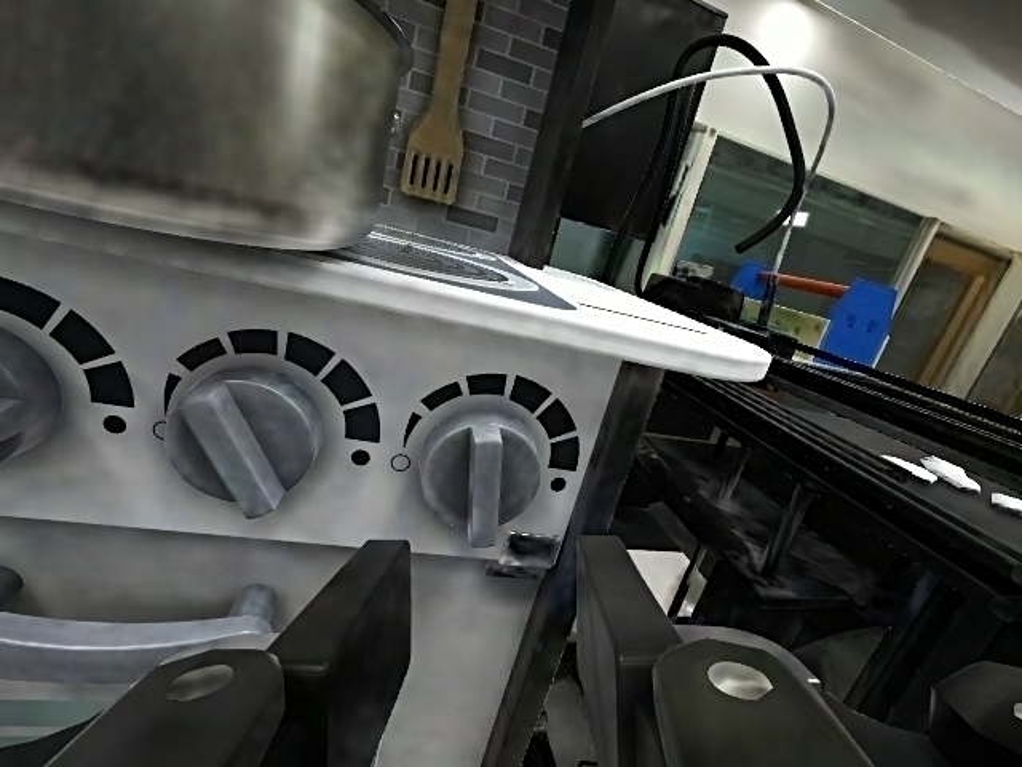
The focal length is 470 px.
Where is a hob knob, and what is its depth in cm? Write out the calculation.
Pixel: (497, 480)
Edges: (438, 515), (522, 422)
Apparent size = √((522 − 438)² + (515 − 422)²) = 125 px
True size ≈ 4.1 cm
Distance = focal length × true size / apparent size = 470 × 4.1 / 125 = 15.4 cm
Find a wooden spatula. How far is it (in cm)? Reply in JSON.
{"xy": [425, 141], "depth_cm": 35.5}
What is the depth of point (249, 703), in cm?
3.4
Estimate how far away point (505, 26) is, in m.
0.35
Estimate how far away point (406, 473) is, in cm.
16.2
